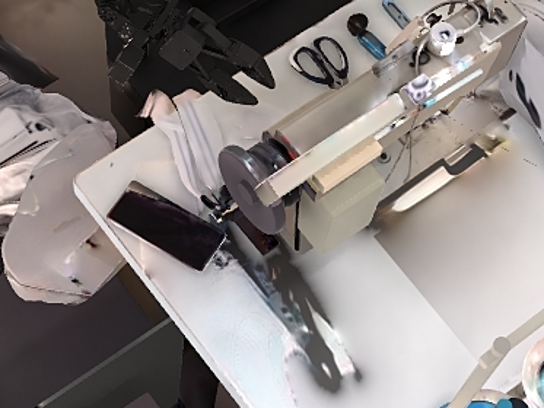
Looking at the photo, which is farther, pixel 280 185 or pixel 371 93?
pixel 371 93

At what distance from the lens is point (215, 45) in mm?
2012

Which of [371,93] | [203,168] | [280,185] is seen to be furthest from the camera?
[203,168]

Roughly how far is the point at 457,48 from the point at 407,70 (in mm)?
87

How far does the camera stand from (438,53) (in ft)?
6.393

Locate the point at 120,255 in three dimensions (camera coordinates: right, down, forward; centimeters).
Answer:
(-23.9, 8.1, 214.6)

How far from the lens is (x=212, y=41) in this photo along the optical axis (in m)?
2.007

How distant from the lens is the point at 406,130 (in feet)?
6.611

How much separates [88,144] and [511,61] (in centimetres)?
70.4

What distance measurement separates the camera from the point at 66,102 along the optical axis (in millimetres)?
2318

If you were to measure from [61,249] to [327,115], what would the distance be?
1.648 feet

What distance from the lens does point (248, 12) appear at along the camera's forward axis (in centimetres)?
283.8

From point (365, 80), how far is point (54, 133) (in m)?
0.624

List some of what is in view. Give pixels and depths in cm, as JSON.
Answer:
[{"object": "sewing machine", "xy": [342, 123], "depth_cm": 189.7}]

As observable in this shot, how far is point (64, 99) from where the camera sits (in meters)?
2.322

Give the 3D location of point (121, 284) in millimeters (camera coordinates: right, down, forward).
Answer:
(-264, 142, 2400)

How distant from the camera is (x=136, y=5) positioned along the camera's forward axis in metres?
1.999

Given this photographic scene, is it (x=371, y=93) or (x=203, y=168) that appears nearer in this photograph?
(x=371, y=93)
